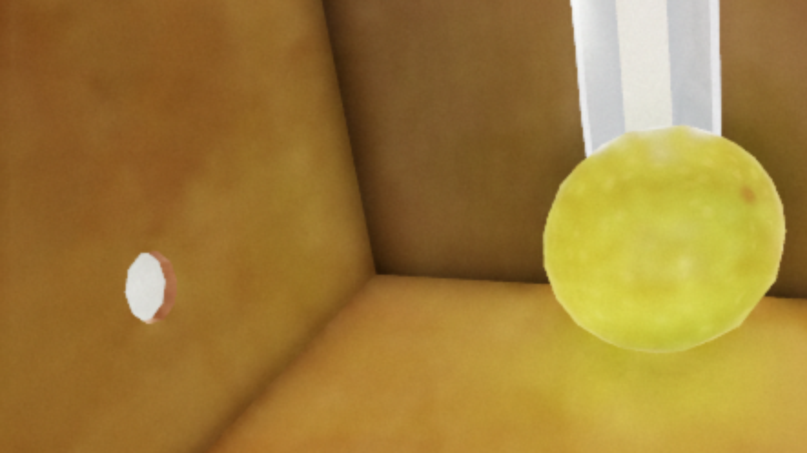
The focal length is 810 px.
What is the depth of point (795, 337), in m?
0.211
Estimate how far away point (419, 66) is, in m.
0.234
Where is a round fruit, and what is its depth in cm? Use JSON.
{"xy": [694, 208], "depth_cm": 17.2}
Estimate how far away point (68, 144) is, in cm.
15.6
